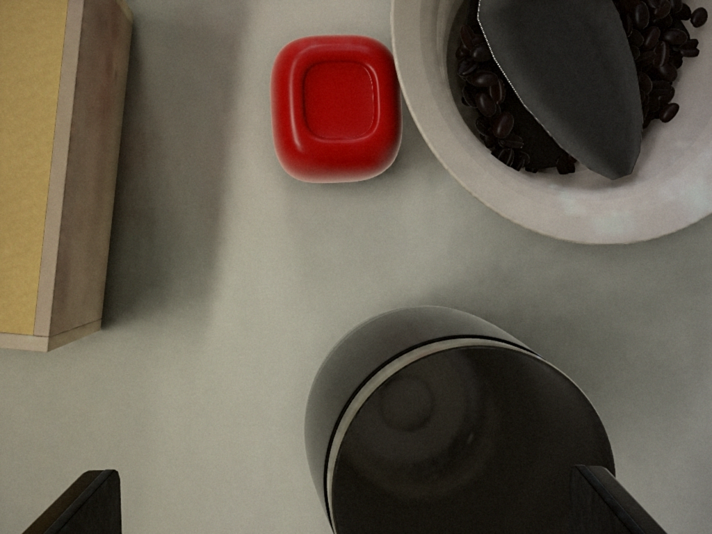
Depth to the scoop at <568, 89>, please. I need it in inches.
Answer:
10.2
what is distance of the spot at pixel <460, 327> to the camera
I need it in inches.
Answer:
7.9
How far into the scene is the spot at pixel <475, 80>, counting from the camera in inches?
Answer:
10.2
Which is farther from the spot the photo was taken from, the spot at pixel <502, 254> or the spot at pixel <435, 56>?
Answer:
spot at pixel <502, 254>
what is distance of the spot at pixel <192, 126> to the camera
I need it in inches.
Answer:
11.1
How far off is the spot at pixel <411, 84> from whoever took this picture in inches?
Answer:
9.2
